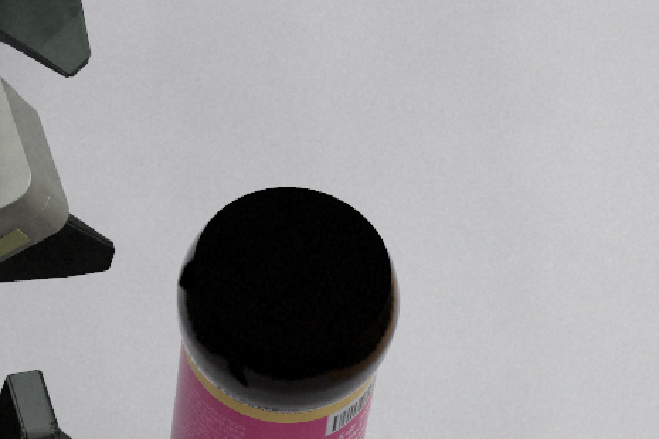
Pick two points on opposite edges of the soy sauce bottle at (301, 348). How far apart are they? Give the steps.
Actual size ≈ 6.0 cm
Opposite edges: (181, 340), (385, 355)
Apparent size = √((385 - 181)² + (355 - 340)²) = 205 px
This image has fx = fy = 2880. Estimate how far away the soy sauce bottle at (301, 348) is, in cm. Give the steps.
Distance from the camera = focal length × actual size / apparent size = 2880 × 6.0 / 205 = 84.3 cm
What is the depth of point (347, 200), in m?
1.136
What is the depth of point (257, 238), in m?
0.842
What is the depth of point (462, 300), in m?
1.111
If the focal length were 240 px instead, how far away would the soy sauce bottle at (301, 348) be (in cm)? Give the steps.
Distance from the camera = focal length × actual size / apparent size = 240 × 6.0 / 205 = 7.0 cm
